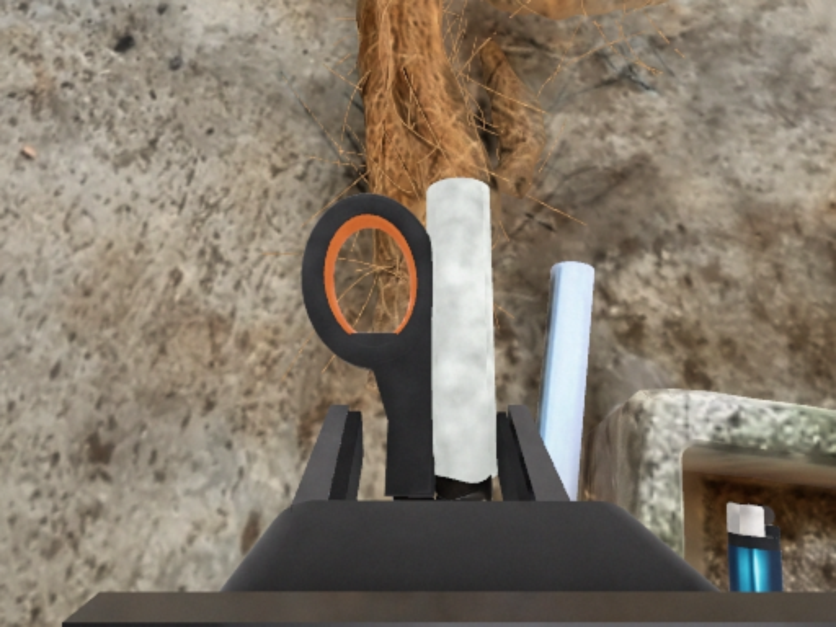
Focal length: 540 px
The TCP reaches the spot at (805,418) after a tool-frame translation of 12 cm to the right, 2 cm down and 4 cm forward.
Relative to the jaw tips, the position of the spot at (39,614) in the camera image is lower.
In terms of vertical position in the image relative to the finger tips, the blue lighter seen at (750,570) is further down.
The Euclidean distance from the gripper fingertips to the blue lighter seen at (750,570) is 15 cm.
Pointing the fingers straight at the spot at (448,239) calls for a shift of 0 cm to the right and 4 cm up.
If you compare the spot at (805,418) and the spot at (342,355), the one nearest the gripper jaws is the spot at (342,355).
